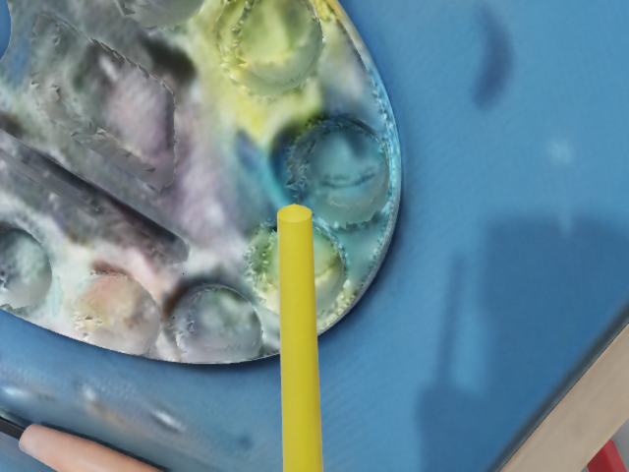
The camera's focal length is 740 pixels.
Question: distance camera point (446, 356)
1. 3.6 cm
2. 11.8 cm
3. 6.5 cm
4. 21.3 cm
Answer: 4

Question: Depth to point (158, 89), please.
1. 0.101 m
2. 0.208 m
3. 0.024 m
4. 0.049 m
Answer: 2

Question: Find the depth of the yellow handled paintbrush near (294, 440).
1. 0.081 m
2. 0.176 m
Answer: 1

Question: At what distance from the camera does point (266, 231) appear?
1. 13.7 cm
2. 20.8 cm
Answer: 2

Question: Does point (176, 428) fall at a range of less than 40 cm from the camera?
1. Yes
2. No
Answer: 1

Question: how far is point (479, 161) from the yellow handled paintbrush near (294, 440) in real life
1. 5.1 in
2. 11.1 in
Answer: 1

